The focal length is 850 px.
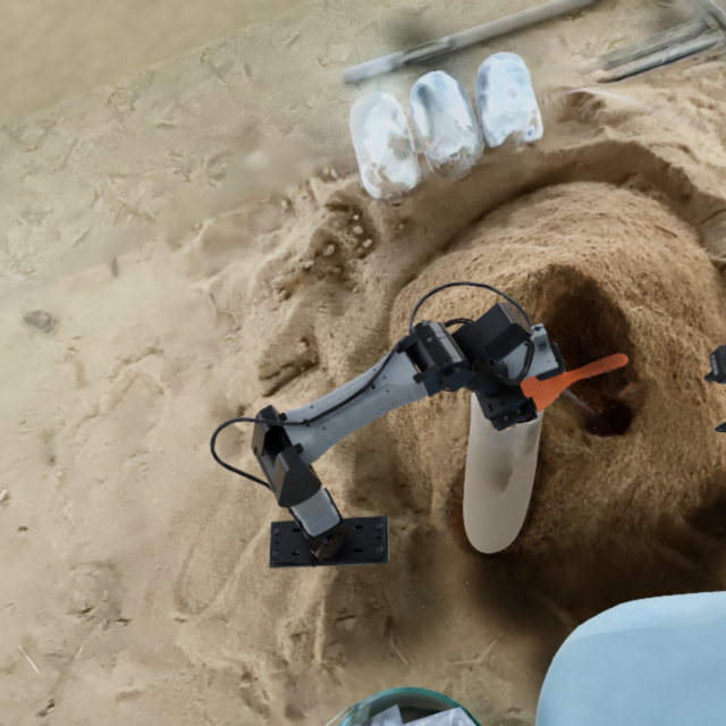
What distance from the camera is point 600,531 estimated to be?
1.461 meters

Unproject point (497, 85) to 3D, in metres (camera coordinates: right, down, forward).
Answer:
(0.283, -0.585, 1.789)

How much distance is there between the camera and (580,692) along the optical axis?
1.184 metres

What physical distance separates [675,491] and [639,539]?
103mm

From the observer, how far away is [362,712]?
1269 mm

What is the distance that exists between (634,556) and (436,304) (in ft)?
1.894

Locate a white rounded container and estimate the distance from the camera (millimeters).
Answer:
[379, 162], 1782 millimeters

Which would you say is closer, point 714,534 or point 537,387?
point 537,387

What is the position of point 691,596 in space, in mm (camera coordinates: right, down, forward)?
(488, 347, 1262)

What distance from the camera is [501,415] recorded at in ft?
3.932

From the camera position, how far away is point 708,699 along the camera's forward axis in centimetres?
112.9

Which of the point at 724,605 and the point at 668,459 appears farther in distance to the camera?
the point at 668,459

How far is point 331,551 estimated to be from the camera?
1.423 m

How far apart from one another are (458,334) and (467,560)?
569 millimetres

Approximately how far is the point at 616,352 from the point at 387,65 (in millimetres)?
958

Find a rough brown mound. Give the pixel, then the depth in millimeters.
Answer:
[648, 396], 1445 millimeters

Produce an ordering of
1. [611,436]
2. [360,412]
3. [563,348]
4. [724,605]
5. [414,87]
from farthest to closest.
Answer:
1. [414,87]
2. [563,348]
3. [611,436]
4. [724,605]
5. [360,412]

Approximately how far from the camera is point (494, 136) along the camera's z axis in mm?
1767

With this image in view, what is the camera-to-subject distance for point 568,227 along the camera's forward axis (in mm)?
1600
